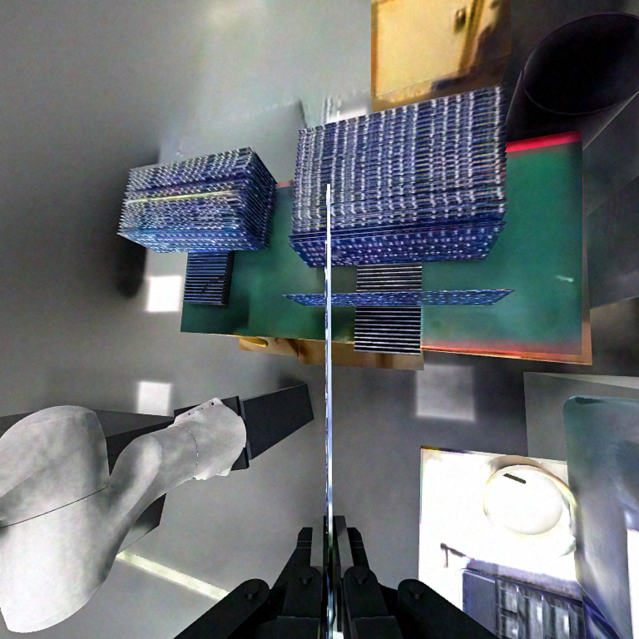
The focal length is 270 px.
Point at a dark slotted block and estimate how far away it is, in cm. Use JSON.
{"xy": [207, 272], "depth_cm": 73.0}
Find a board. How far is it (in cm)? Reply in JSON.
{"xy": [329, 616], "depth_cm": 11.3}
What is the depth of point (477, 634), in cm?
7.7
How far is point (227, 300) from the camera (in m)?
0.719
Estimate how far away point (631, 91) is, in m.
0.580
